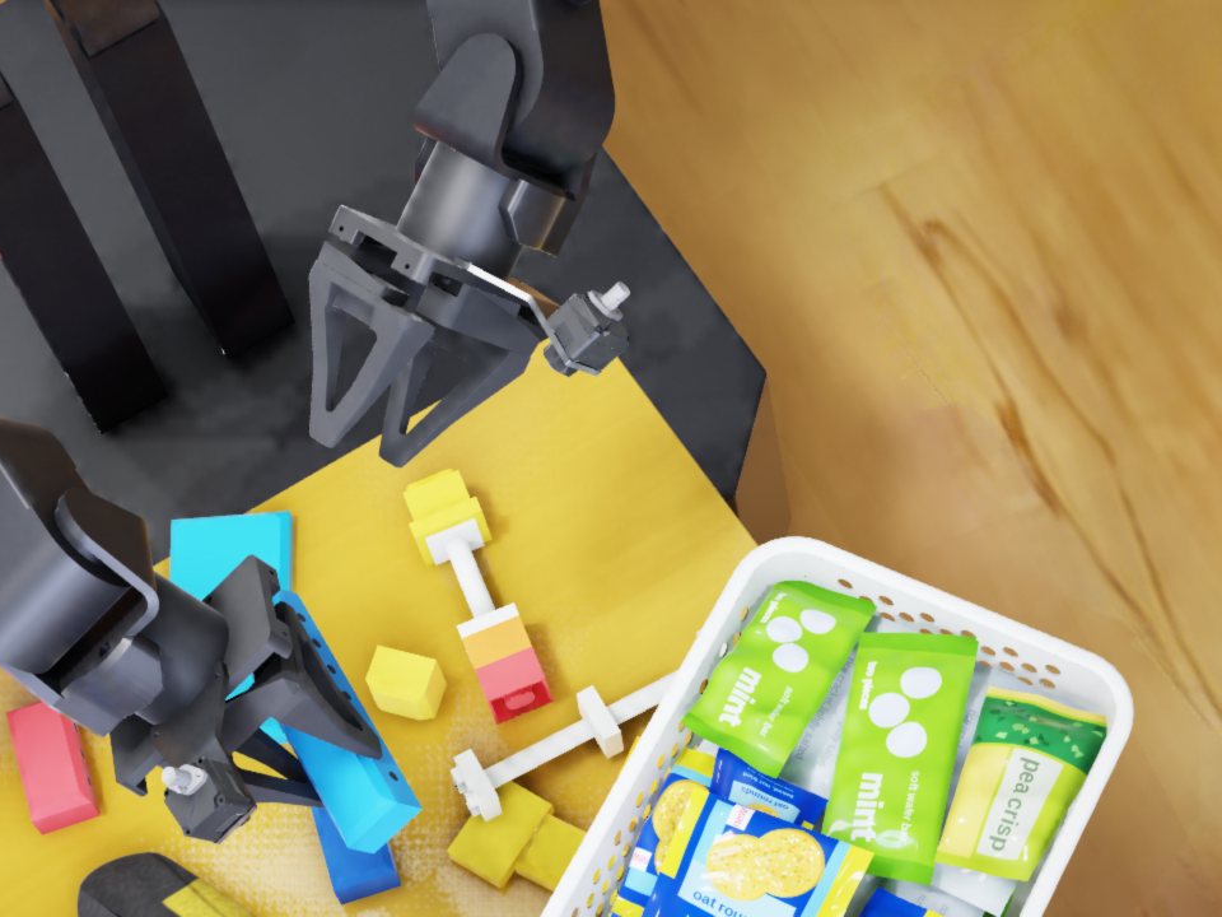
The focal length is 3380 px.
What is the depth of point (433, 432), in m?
1.573
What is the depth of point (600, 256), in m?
2.156
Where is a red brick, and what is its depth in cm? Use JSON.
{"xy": [35, 743], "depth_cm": 176.5}
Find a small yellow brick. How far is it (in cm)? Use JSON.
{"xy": [421, 688], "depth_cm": 173.1}
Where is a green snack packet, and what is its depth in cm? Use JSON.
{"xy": [896, 808], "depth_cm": 158.2}
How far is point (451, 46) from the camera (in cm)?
153.9
